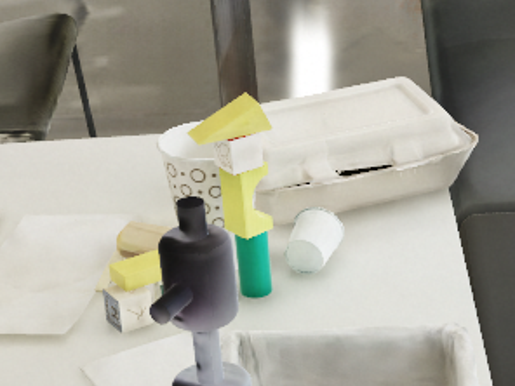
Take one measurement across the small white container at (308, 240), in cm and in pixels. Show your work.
Physical size ~ 6.1 cm
Endpoints: (289, 265), (332, 212)
Size in pixels = sqrt((332 - 289)**2 + (265 - 212)**2) = 68 px
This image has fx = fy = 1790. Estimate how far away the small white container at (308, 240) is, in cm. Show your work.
Distance from the camera = focal length * physical size / size in pixels = 1790 * 6.1 / 68 = 160.6 cm
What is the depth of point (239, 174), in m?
1.47
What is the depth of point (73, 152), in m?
1.83
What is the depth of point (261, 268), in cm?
153.0
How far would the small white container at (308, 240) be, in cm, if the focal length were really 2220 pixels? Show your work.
Distance from the camera = focal length * physical size / size in pixels = 2220 * 6.1 / 68 = 199.1 cm
